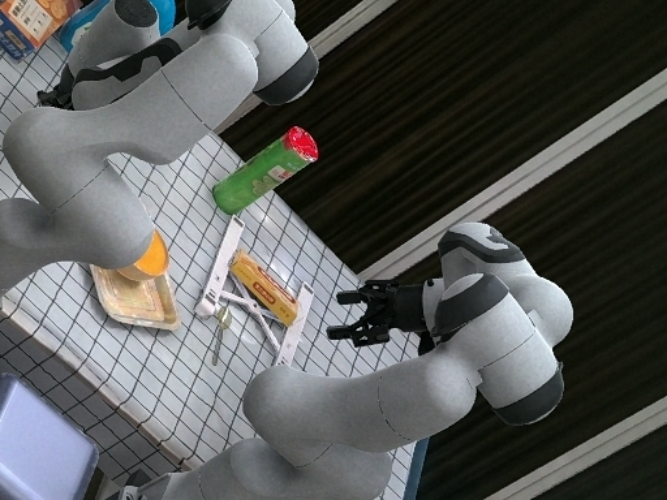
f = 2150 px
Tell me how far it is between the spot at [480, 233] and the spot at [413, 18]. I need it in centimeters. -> 117
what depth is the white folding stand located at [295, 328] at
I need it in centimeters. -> 380
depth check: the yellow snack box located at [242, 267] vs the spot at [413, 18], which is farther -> spot at [413, 18]
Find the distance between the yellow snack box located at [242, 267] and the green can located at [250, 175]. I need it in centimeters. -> 17
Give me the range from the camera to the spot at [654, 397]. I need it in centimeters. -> 393
